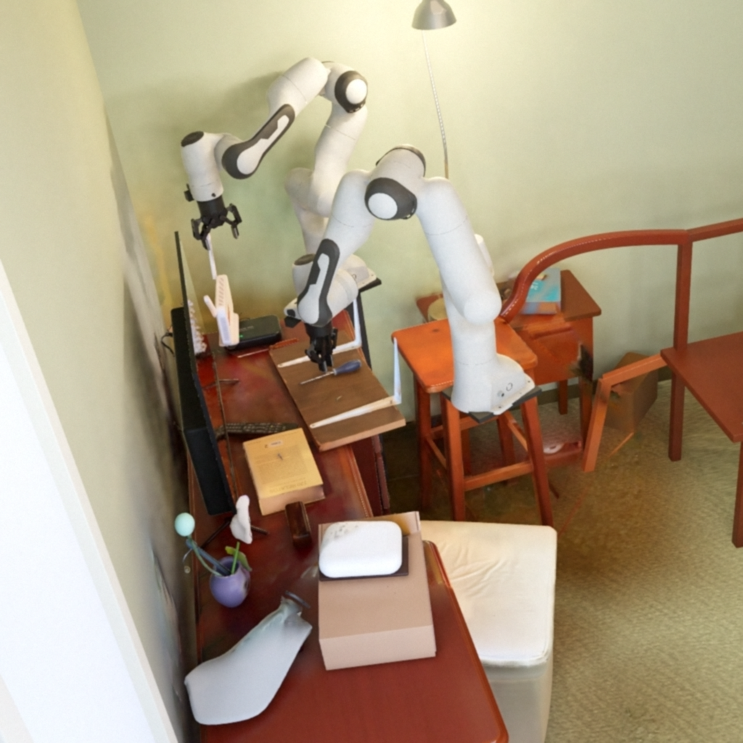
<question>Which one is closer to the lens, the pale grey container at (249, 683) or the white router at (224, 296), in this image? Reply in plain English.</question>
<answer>The pale grey container sits closer.</answer>
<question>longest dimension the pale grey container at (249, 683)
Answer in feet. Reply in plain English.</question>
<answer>0.9 ft end to end.</answer>
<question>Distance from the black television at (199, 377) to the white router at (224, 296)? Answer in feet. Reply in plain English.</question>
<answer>Best guess: 3.0 ft.</answer>
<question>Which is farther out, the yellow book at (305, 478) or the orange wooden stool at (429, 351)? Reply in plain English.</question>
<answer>The orange wooden stool is farther.</answer>
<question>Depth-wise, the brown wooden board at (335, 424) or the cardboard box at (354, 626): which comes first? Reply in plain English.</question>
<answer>Closer: the cardboard box</answer>
